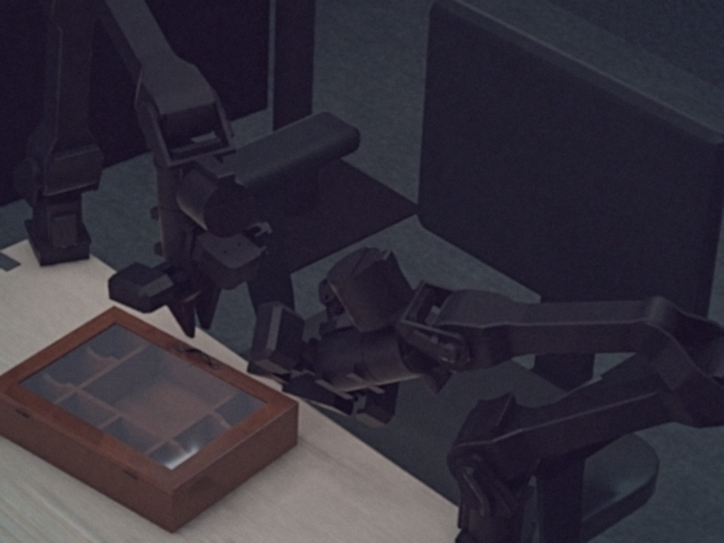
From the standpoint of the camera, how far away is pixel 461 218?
3.066 m

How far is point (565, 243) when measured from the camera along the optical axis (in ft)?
9.668

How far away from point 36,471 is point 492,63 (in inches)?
28.77

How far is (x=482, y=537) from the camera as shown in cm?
248.4

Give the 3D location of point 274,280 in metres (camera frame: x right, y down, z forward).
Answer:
(-0.105, 0.011, 3.054)

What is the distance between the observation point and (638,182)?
9.255 ft

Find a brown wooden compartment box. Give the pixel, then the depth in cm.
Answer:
[112,432], 257.3 cm

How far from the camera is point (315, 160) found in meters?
3.016

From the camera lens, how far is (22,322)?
2821 millimetres

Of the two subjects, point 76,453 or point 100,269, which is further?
point 100,269

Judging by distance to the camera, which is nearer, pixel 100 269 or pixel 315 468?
pixel 315 468

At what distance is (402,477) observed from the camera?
261.9 centimetres

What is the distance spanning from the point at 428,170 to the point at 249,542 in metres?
0.706

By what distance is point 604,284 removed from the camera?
292.4cm

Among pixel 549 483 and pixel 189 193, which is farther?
pixel 549 483

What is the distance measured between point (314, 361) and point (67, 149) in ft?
1.636

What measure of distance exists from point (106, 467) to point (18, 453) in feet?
0.408

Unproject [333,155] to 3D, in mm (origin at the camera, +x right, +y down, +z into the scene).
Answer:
(-34, -139, 3035)
